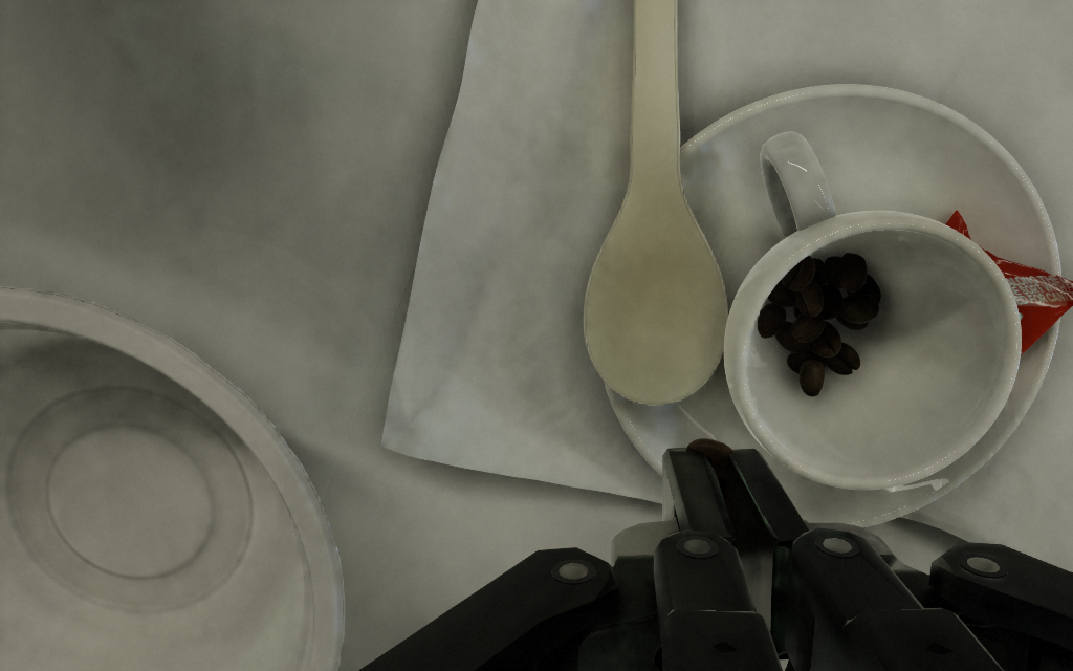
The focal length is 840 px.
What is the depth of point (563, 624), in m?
0.108
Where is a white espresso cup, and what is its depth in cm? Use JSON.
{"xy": [932, 387], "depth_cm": 20.9}
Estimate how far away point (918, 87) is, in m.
0.223
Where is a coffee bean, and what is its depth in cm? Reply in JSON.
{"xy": [851, 273], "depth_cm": 21.7}
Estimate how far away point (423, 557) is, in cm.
26.2
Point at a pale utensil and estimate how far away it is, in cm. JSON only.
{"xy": [674, 308], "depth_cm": 21.8}
